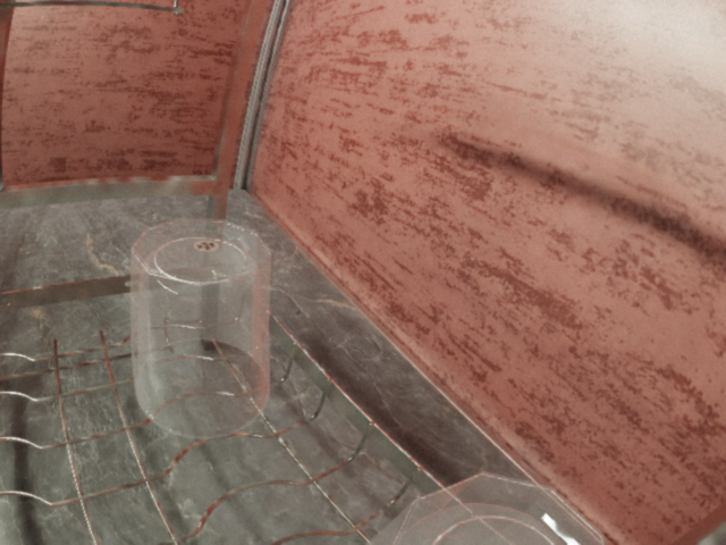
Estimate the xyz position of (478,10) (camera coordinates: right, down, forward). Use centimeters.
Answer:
(11.1, -25.3, 27.1)

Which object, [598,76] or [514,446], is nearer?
[598,76]

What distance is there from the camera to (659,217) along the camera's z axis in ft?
0.602

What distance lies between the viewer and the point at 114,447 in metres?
0.178

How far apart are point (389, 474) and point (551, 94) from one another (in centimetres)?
31.4

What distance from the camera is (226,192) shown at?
9.19 inches

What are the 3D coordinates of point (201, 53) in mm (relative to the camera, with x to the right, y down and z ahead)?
(-321, -434, 574)

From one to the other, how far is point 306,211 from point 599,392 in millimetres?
479

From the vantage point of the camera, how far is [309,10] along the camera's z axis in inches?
21.09

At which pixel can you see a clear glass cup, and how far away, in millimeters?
(201, 323), 132 millimeters

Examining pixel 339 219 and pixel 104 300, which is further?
pixel 339 219

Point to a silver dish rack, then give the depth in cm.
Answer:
(340, 395), 18.0 cm

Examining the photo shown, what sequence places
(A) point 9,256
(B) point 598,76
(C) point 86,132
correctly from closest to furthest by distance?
(B) point 598,76
(A) point 9,256
(C) point 86,132

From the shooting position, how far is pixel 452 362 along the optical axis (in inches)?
13.89

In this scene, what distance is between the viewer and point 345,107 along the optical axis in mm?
461

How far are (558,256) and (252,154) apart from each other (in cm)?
66.3

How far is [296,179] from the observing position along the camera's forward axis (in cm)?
59.2

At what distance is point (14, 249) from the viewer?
12.06 inches

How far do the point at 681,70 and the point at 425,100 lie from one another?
0.250m
